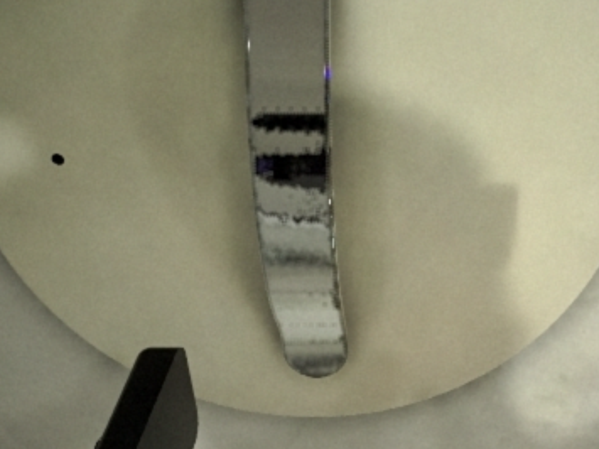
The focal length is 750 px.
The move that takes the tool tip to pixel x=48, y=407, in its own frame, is six inches to the left, five inches down and four inches forward.
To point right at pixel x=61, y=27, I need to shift four inches to the left and one inch up.
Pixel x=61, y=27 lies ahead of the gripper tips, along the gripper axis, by four inches.
